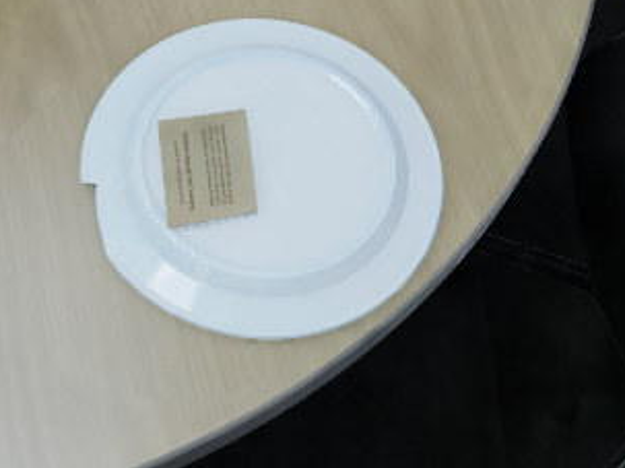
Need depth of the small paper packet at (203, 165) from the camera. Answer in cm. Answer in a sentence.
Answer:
Looking through the camera, the small paper packet at (203, 165) is about 56.3 cm away.
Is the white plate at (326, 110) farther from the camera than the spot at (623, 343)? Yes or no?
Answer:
no
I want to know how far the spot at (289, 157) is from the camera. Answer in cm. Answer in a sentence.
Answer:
The spot at (289, 157) lies at roughly 57.5 cm from the camera.
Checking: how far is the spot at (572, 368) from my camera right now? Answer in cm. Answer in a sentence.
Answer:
In camera coordinates, the spot at (572, 368) has a depth of 134.6 cm.
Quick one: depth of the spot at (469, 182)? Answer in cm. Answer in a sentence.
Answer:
In camera coordinates, the spot at (469, 182) has a depth of 59.6 cm.
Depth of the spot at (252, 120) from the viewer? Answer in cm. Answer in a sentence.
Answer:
The camera is separated from the spot at (252, 120) by 58.2 cm.
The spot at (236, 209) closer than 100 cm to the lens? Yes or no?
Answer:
yes
